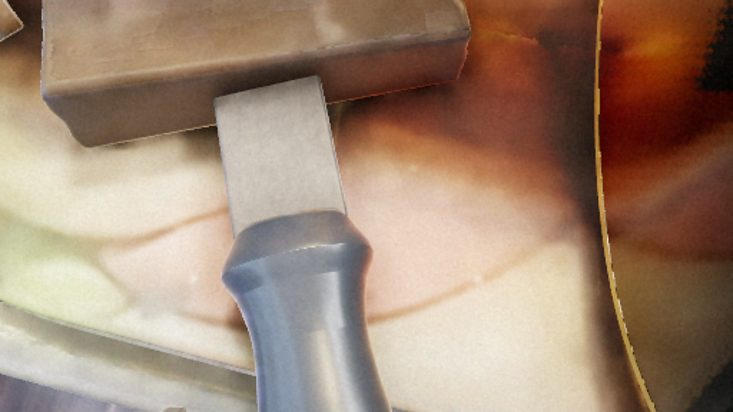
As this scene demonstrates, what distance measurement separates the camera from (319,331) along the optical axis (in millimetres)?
118

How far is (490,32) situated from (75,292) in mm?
111

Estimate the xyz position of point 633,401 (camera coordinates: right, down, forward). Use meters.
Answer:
(0.054, 0.039, 0.137)

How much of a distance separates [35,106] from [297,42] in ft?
0.21

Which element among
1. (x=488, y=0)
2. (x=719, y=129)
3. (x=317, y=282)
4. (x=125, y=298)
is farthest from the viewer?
(x=488, y=0)

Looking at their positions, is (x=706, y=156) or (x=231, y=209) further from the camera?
(x=231, y=209)

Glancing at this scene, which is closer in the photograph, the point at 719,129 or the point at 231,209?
the point at 719,129

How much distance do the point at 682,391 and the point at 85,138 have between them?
124mm

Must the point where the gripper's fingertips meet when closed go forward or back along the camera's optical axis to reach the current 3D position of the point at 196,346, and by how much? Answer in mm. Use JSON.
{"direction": "forward", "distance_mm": 29}

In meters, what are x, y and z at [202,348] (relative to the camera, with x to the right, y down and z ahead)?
(-0.033, 0.029, 0.138)

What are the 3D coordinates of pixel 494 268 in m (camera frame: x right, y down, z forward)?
(0.027, 0.013, 0.146)

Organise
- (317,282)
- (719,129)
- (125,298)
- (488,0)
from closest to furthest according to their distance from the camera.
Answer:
1. (719,129)
2. (317,282)
3. (125,298)
4. (488,0)

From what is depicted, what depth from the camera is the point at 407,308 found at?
142 millimetres

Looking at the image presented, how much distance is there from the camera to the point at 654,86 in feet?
0.37

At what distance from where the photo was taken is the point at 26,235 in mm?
145

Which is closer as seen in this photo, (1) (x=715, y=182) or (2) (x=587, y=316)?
(1) (x=715, y=182)

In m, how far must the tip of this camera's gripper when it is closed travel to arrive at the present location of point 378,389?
0.01

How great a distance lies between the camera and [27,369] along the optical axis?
0.486 feet

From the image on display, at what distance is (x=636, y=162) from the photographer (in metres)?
0.12

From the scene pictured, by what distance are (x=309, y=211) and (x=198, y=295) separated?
0.03 metres

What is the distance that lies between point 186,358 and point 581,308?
0.09 m

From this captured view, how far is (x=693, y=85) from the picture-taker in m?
0.10

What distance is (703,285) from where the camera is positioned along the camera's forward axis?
0.10 m

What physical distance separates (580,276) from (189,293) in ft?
0.27

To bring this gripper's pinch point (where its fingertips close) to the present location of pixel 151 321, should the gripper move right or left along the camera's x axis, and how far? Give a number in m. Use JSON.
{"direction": "left", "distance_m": 0.040}

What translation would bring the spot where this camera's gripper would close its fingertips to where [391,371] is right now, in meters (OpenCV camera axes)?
(0.009, -0.004, 0.029)

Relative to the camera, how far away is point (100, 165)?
15.1 centimetres
